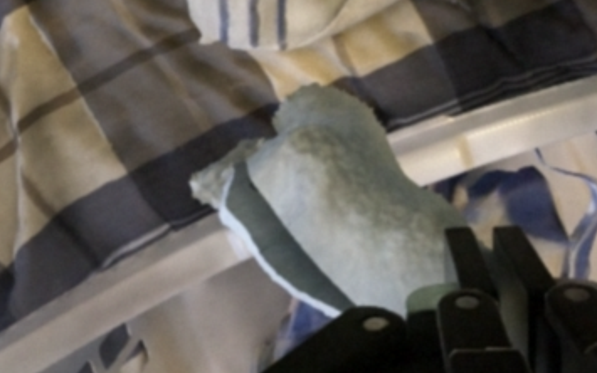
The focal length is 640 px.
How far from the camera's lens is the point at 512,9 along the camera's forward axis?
520mm

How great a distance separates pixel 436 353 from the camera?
0.117 meters

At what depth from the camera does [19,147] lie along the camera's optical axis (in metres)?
0.551

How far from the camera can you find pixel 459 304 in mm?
121

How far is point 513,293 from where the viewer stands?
0.464 ft

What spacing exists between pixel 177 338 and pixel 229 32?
300 millimetres

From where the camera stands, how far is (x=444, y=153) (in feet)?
1.048

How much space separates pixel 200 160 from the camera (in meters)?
0.565

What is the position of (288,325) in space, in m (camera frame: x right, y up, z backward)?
(-0.006, -0.113, -0.550)

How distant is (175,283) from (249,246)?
147 millimetres

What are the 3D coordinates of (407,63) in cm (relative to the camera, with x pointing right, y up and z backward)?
(9.4, 10.6, -53.7)

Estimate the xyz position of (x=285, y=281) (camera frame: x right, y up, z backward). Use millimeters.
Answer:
(-3, -28, -202)

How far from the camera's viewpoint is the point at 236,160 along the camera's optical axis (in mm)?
224

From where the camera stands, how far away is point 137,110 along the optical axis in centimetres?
55.1
